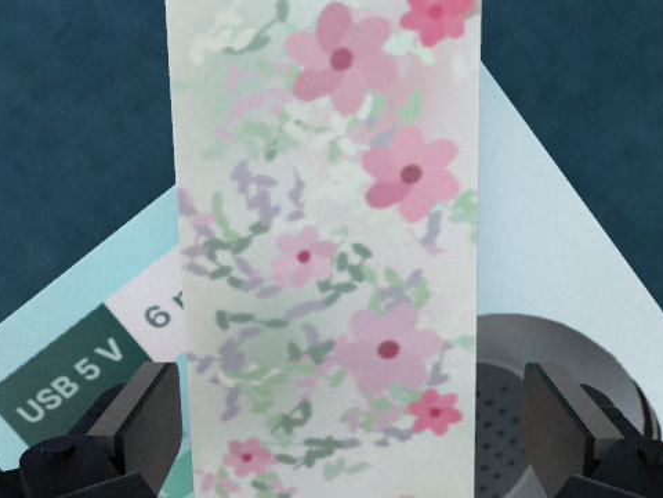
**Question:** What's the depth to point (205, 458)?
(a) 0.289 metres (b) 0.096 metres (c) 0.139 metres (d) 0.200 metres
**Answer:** (c) 0.139 metres

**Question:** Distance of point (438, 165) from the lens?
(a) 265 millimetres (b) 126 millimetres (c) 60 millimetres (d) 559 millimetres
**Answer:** (b) 126 millimetres

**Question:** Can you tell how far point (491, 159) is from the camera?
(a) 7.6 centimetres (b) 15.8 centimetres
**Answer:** (b) 15.8 centimetres

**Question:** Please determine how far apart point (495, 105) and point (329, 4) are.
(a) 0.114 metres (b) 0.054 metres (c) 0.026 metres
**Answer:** (b) 0.054 metres

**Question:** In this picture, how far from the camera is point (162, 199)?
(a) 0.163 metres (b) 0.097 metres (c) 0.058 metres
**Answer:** (a) 0.163 metres

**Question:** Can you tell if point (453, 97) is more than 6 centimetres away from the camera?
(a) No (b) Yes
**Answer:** (b) Yes

